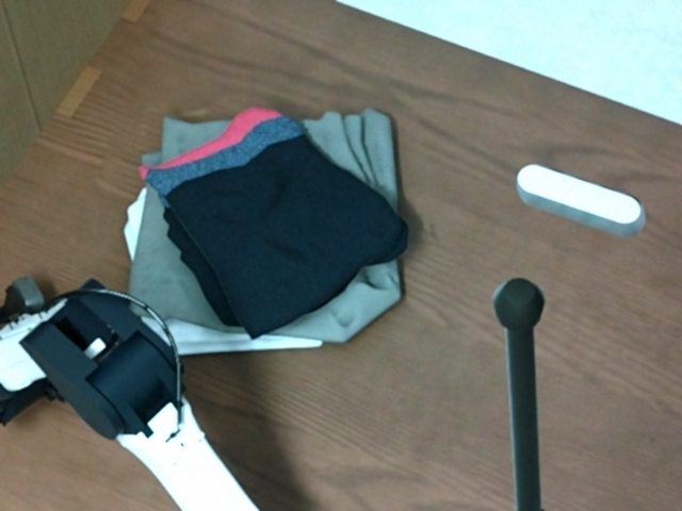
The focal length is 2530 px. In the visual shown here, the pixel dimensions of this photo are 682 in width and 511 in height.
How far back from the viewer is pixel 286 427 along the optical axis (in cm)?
266.4

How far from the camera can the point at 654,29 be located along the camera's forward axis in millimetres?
2762

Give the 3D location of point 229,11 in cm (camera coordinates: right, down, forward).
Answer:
(-13.1, -28.9, 298.2)

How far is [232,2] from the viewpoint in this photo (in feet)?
9.808

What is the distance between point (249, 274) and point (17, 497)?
0.337 metres

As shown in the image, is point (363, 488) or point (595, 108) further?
point (595, 108)

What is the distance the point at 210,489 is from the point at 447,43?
2.626ft

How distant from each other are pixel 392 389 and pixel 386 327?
78 mm

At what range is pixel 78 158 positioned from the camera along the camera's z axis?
2.870 metres

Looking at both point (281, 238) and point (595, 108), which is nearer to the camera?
point (281, 238)

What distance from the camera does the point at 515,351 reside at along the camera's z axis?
176.7 centimetres

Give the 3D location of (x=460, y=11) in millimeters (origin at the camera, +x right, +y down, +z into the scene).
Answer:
(137, -280, 2893)

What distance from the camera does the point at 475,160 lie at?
112.17 inches

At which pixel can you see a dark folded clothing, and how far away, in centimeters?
[289, 231], 268.4 centimeters

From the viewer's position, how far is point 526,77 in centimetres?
291.3

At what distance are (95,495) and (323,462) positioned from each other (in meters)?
0.239

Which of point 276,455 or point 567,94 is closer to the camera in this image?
point 276,455

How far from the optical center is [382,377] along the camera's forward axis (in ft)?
8.838
